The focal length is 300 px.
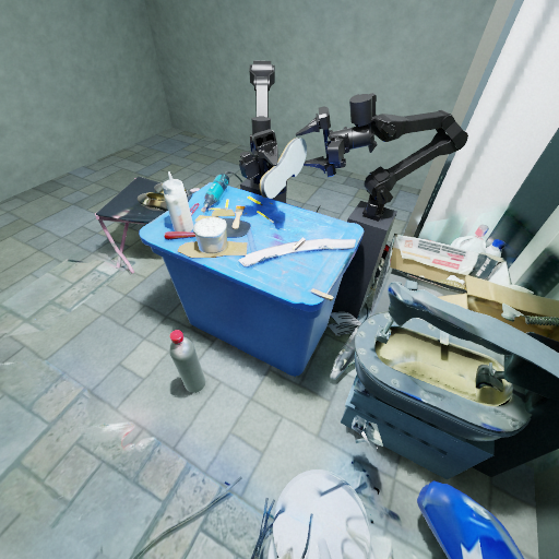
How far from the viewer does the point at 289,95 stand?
2264 millimetres

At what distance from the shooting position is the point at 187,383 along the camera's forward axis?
1054 mm

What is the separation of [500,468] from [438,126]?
40.45 inches

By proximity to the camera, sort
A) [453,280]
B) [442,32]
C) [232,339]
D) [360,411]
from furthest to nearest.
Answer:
[442,32], [453,280], [232,339], [360,411]

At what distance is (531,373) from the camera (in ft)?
2.046

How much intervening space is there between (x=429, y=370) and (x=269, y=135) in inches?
31.85

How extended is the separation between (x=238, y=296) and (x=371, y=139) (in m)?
0.604

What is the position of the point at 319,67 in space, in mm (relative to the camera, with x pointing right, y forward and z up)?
(274, 2052, 1461)

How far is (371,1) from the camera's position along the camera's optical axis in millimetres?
1718

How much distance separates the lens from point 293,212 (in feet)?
3.495

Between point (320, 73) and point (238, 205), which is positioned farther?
point (320, 73)

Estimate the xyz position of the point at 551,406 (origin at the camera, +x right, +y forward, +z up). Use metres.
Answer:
(0.595, 0.651, -0.278)

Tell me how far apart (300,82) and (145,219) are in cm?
163.9

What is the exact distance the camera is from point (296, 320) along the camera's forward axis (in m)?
0.880

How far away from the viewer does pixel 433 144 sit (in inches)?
36.51

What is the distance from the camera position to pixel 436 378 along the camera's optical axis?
2.783 feet

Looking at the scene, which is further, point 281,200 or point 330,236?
point 281,200
